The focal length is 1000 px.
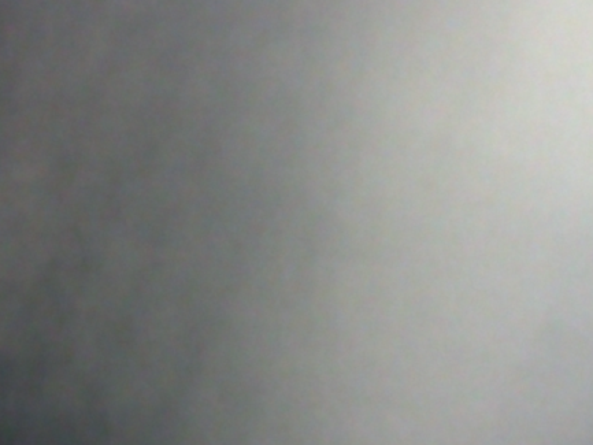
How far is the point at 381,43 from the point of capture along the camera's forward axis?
0.237 feet

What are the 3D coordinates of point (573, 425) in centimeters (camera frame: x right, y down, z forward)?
(1.8, 1.3, 6.3)

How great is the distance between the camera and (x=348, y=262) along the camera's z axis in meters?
0.067

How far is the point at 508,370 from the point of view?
65 millimetres

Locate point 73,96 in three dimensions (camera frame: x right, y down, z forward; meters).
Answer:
(-0.016, -0.009, 0.071)

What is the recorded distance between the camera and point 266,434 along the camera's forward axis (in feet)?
0.209

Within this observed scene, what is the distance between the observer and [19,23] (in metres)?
0.073

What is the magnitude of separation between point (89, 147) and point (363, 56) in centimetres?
2.0

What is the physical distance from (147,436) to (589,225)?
0.033 meters

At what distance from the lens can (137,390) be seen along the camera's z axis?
65 mm

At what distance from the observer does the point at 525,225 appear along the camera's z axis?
0.068 m

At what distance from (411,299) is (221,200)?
15 mm

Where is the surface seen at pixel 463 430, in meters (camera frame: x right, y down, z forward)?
(0.011, 0.013, 0.063)

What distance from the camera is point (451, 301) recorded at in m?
0.066

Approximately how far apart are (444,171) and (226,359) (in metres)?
0.020

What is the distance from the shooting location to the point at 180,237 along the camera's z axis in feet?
0.223
